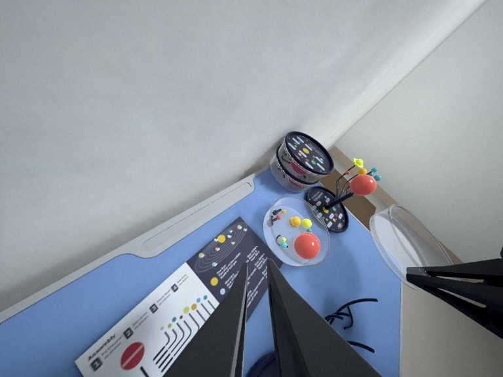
estimated depth of the clear round container located at (412,251) - 10.2 in
gripper approach distance the red planet ball located at (306,245) - 4.4 in
distance camera to the solar system model located at (320,198) - 14.9 in
fingertip offset to the point at (204,19) - left by 1.2 in / up by 6.1 in / forward by 1.1 in
